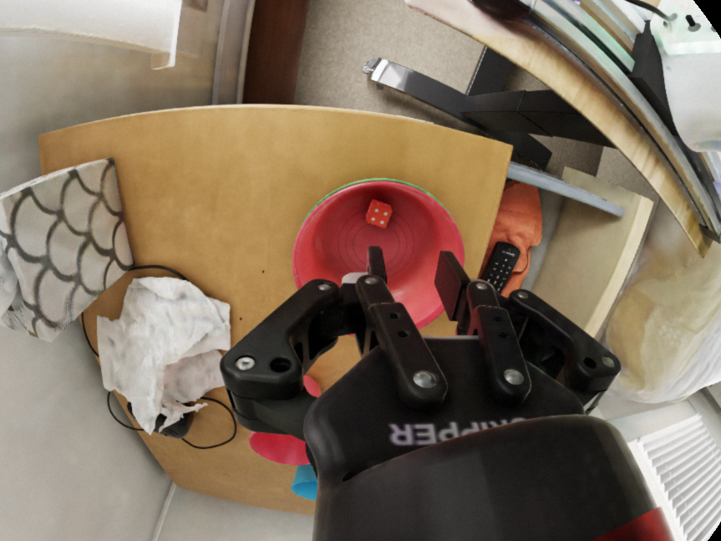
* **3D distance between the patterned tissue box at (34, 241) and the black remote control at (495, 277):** 57.8 centimetres
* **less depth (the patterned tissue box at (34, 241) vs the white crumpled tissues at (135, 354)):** The patterned tissue box
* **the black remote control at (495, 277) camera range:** 48.3 centimetres
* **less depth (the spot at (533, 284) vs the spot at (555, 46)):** The spot at (555, 46)
